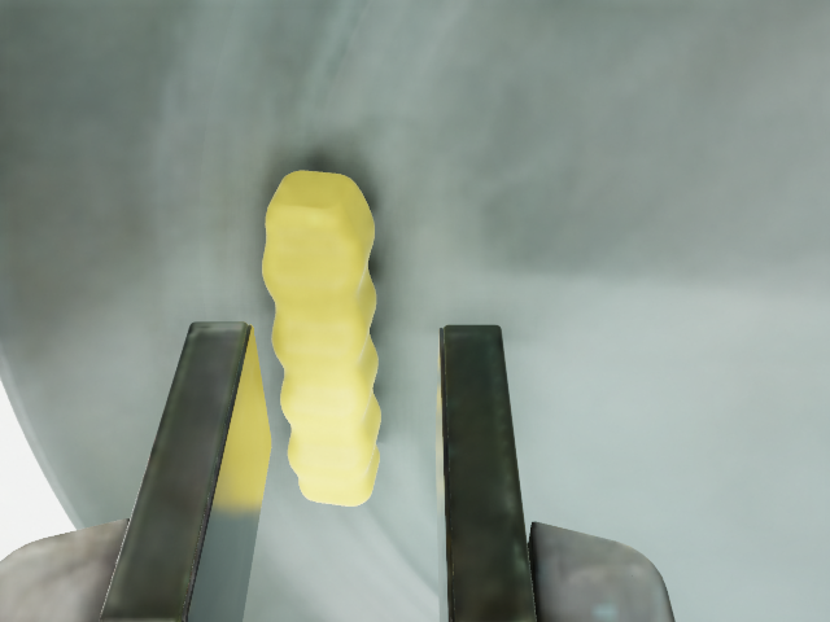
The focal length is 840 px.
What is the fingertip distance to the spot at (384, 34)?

4 cm away.

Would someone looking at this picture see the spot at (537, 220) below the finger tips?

No.

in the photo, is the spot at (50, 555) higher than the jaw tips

No.

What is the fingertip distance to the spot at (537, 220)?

3 cm away.

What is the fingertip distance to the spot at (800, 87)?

6 cm away.

